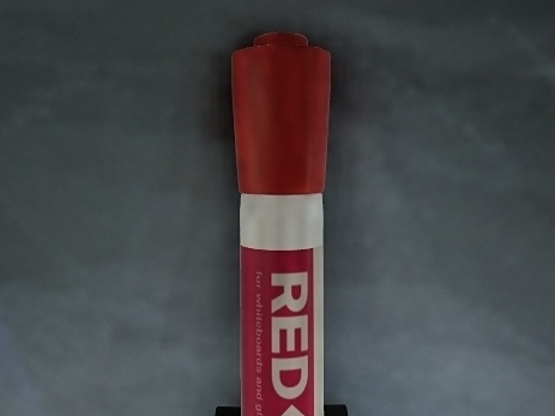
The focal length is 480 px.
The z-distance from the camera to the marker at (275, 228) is 3.3 inches.
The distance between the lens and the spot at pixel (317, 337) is 3.5 inches.
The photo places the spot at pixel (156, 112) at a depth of 3.7 inches.
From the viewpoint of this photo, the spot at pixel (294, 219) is 3.3 inches away.
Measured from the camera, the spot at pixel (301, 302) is 3.4 inches away.
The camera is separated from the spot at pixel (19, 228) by 4.1 inches.
